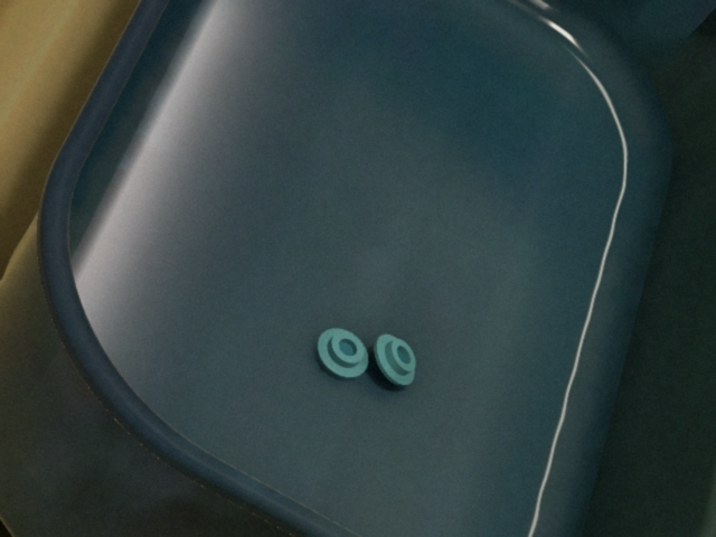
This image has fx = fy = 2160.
Input: What's the camera's distance to the teal round disc near (394, 365)?
Output: Approximately 44.3 centimeters
Input: What's the camera's distance to the spot at pixel (246, 152)?
Output: Approximately 46.3 centimeters
Input: What's the camera's distance to the spot at pixel (342, 461)?
Output: Approximately 43.1 centimeters
Input: What's the camera's distance to the spot at pixel (665, 217)?
Output: Approximately 49.7 centimeters
